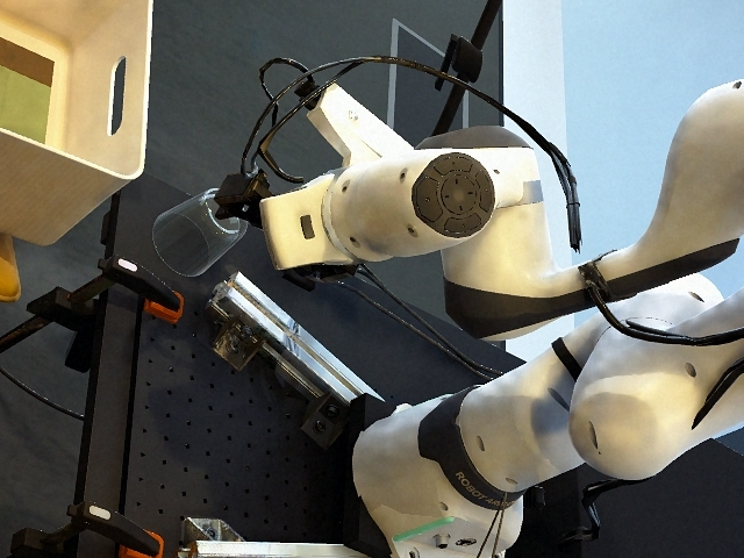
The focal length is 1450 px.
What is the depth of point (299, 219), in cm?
125.2
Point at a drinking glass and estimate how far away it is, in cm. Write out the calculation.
Location: (190, 237)
Edge pixels: (174, 206), (219, 257)
Size in the image = √((219 - 174)² + (257 - 206)²) = 68 px
Physical size ≈ 7.1 cm
Depth = focal length · physical size / size in the image = 1450 · 7.1 / 68 = 151.4 cm
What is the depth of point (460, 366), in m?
1.804
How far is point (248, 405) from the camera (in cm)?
151.3
